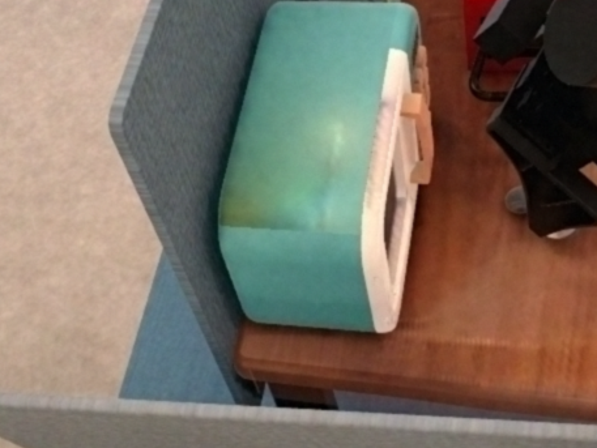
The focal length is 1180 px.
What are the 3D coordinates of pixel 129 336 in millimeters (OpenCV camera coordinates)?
(-239, 159, 1670)

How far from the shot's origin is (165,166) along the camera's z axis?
0.700m

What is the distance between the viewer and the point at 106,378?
1.639 metres

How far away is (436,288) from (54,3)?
4.520 ft

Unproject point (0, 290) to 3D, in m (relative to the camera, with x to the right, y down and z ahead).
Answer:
(-0.443, 0.099, 1.747)

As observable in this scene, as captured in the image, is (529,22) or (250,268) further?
(250,268)

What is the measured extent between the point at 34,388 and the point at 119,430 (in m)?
0.931

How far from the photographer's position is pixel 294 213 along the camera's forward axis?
74.7 cm

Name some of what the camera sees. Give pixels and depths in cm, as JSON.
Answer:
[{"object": "teal toy microwave", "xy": [312, 150], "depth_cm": 76.6}]

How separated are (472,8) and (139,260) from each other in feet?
3.050

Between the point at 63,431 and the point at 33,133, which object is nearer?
the point at 63,431

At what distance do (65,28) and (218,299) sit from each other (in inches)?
51.46

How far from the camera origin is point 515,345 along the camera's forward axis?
83.7 centimetres

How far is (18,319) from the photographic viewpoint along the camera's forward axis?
171.4 centimetres

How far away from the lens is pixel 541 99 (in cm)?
74.5

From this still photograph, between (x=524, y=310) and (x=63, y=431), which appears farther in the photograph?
(x=524, y=310)

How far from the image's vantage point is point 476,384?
0.825m

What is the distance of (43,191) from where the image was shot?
1.837m
